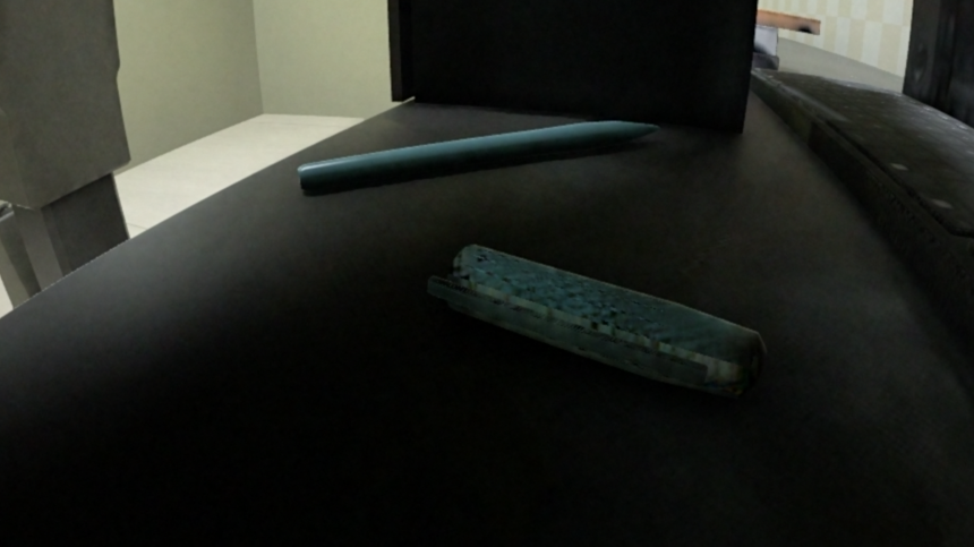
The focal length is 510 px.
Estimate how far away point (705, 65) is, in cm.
19.2
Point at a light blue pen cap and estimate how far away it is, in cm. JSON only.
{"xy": [635, 324], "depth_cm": 6.6}
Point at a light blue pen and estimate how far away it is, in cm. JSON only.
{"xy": [560, 143], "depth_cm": 16.2}
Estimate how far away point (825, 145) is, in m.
0.166
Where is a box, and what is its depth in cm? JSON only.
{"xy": [570, 2], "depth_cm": 20.0}
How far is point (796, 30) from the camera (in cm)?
31.2
